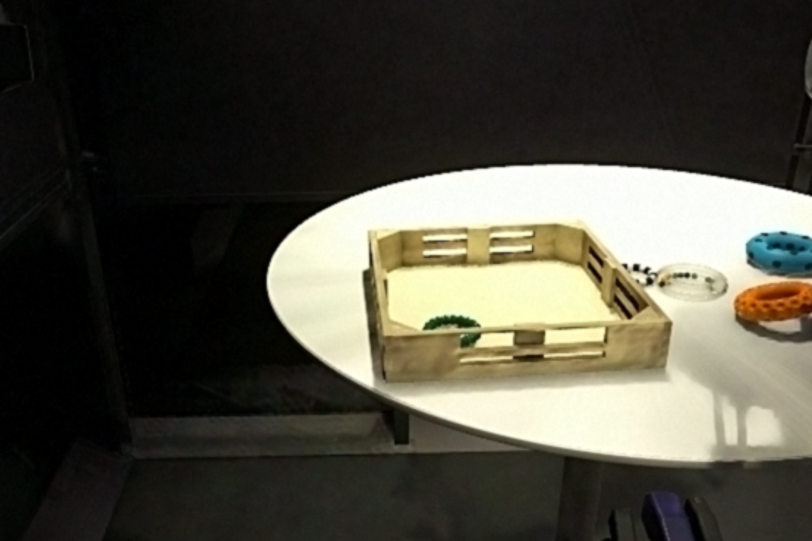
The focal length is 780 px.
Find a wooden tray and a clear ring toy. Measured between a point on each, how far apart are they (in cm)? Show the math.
Wooden tray: pixel (547, 298), depth ≈ 93.5 cm
Clear ring toy: pixel (680, 271), depth ≈ 96.5 cm
Offset across the image ≈ 17.3 cm
Depth offset = 96.5 − 93.5 = 3.0 cm
Straight-line distance = √(offset across the image² + depth offset²) = √(17.3² + 3.0²) = 17.6 cm
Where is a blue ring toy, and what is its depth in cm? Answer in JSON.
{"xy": [793, 248], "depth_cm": 103.2}
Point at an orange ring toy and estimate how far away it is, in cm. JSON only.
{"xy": [795, 299], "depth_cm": 83.0}
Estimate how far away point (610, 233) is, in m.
1.137
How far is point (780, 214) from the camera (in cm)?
119.6
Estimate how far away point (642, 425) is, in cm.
69.7
